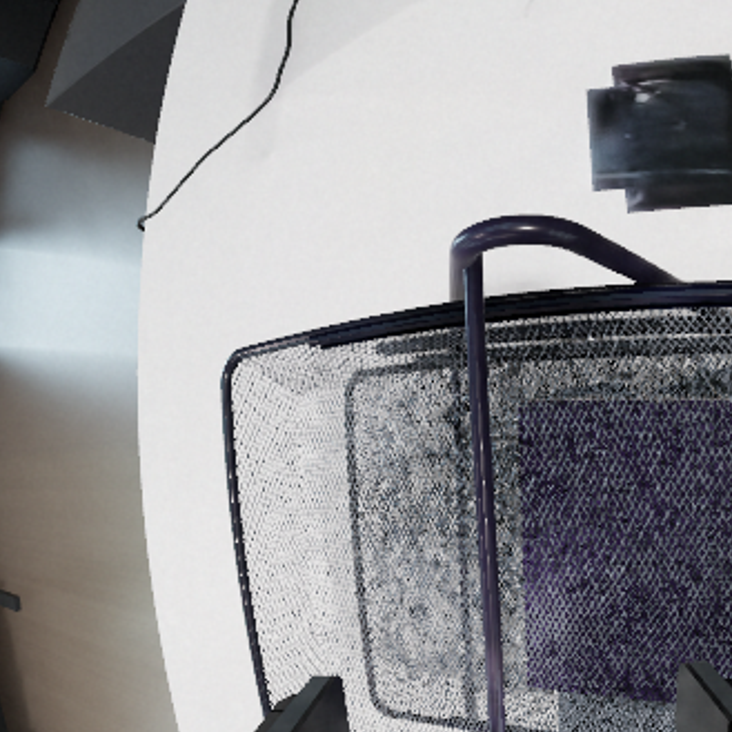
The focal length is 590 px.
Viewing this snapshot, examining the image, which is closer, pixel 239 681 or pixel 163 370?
pixel 239 681

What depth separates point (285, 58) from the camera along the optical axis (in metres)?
0.651

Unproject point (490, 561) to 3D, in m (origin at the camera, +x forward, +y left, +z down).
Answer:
(0.202, -0.044, 0.070)

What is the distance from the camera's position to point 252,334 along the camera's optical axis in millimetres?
621

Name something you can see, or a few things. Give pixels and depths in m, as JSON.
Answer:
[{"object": "black mesh file tray", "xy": [521, 230], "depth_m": 0.184}]

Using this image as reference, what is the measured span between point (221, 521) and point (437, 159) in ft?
1.391

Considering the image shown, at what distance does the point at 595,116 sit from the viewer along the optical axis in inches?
17.69

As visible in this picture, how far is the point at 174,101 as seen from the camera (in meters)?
0.769

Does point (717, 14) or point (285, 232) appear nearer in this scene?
point (717, 14)

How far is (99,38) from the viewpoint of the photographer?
109.4cm

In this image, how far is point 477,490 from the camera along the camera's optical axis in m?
0.206

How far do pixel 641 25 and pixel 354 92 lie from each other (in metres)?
0.281

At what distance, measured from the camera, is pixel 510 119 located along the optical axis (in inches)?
19.31

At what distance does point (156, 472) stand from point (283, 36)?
541mm

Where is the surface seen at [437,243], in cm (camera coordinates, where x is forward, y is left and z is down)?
(51.3, -5.7, -10.7)

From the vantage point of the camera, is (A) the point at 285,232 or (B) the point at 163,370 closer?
(A) the point at 285,232

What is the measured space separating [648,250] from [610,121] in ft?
0.399

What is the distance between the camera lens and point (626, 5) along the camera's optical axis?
0.447 m
